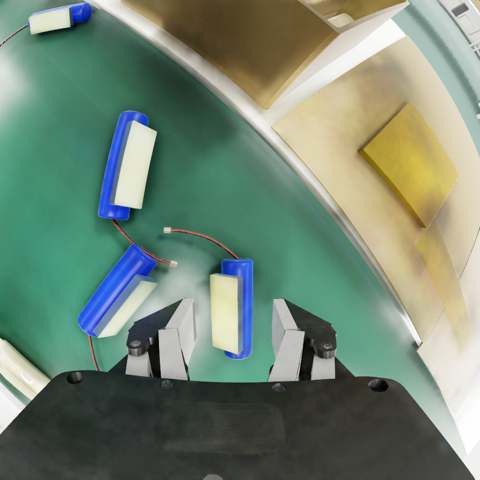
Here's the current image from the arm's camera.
The straight-line distance between the gripper tips and the cardboard mat at pixel (x=364, y=203) is 128 millimeters.
The camera sees pixel (x=405, y=71) at a depth of 173 millimeters.
Pixel (x=256, y=356) sits 55 millimeters from the gripper's fingertips.
The alignment correction needed for pixel (x=465, y=188) in the gripper's frame is 305 millimeters right and 105 millimeters up.
